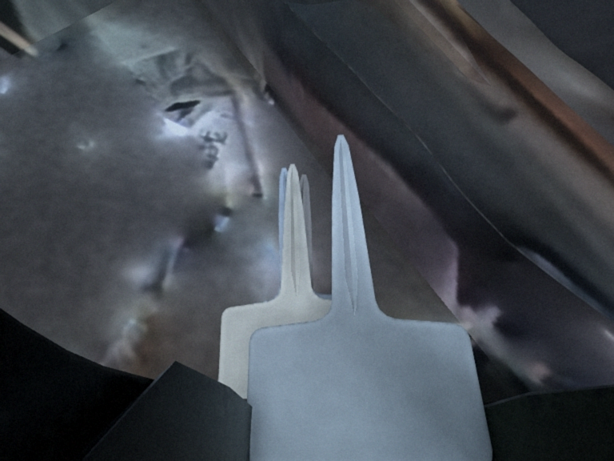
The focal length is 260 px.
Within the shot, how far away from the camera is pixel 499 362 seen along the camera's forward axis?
0.323ft

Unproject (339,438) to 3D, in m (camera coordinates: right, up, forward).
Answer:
(0.009, -0.054, 0.067)

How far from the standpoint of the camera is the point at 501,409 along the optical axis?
6.0 cm

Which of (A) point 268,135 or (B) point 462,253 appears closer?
(B) point 462,253

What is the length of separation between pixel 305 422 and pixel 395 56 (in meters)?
0.10

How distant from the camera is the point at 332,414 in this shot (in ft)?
0.23

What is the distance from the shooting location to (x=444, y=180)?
83mm

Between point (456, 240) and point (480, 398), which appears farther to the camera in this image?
point (456, 240)

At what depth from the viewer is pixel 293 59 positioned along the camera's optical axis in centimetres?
11.3

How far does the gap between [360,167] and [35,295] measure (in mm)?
158

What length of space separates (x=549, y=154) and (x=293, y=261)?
0.09 m

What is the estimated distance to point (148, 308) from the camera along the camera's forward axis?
0.372 ft

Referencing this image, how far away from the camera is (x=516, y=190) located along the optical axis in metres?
0.06

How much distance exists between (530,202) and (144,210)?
15.0 centimetres

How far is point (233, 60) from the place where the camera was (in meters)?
0.15

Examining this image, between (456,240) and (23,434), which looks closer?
(23,434)

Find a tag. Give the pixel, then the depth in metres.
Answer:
(348, 406), 0.069 metres

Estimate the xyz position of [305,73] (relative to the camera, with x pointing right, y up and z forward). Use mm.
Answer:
(-1, 68, 111)
